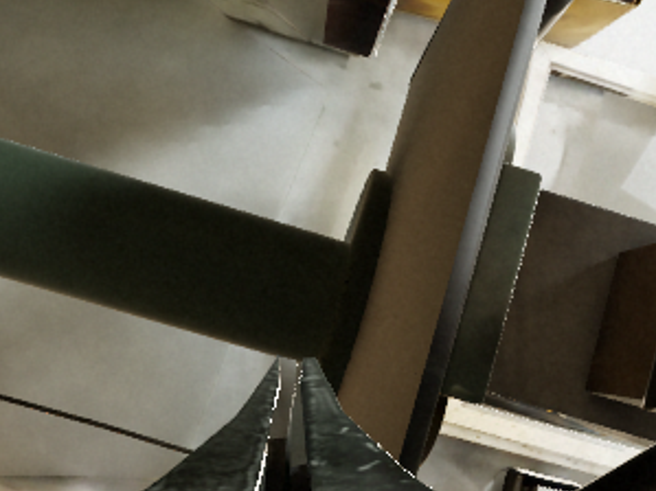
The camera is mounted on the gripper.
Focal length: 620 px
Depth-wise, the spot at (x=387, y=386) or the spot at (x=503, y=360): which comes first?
The spot at (x=503, y=360), by the look of it.

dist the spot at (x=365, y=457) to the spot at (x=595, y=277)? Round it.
About 20 cm apart.

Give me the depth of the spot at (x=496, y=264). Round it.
25 cm, roughly.

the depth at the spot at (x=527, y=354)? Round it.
That's 25 cm.

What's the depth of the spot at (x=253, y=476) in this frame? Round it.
Estimated at 8 cm.

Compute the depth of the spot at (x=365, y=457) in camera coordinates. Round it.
8 cm from the camera.

